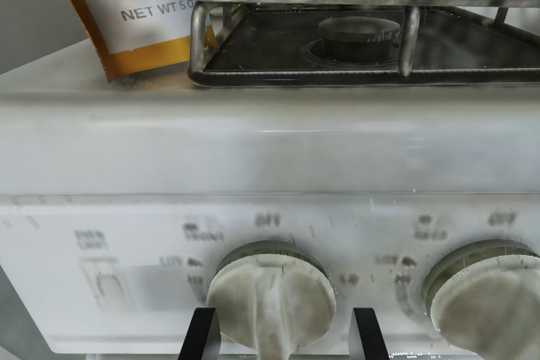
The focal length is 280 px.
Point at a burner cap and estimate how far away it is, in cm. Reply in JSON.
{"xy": [340, 28], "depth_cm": 20.1}
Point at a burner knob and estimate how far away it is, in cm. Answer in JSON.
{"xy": [293, 311], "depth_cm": 10.4}
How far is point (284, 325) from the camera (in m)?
0.094
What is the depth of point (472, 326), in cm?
10.8
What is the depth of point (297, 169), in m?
0.096
